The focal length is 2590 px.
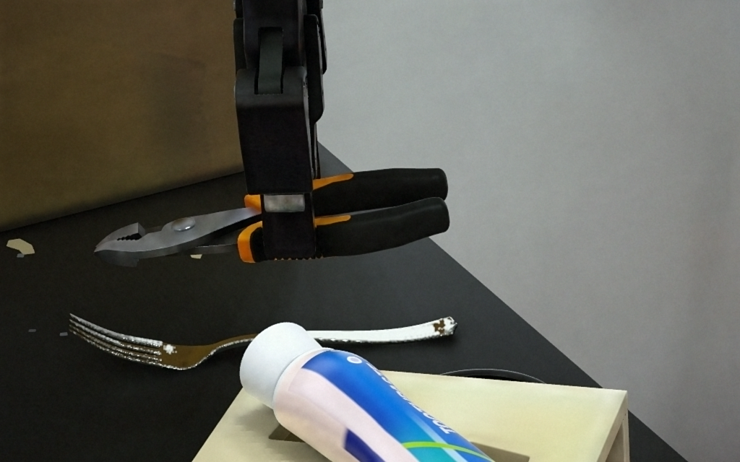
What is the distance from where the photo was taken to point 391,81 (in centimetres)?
202.0

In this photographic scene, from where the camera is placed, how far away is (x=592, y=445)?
0.902 meters

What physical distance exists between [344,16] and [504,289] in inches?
11.66

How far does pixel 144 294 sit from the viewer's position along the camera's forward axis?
1.344 meters

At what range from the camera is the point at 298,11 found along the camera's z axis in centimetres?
104.2

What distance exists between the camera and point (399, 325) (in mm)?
1289

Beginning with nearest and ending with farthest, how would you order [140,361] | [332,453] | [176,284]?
[332,453]
[140,361]
[176,284]

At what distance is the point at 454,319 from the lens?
129.1 centimetres

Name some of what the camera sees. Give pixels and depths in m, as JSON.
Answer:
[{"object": "fork", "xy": [181, 362], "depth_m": 1.270}, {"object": "pliers", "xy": [359, 232], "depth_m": 1.102}]

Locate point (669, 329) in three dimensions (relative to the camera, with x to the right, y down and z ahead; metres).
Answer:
(0.258, 0.085, 2.230)

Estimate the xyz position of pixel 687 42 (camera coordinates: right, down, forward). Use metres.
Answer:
(0.260, -0.155, 2.125)

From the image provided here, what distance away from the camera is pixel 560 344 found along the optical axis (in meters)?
2.186

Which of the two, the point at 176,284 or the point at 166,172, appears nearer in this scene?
the point at 176,284

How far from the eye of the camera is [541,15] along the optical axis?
80.94 inches

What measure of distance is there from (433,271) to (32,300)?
8.25 inches

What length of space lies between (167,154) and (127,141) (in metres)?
0.026

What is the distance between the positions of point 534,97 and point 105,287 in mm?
788

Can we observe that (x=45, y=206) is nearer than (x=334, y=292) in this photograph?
No
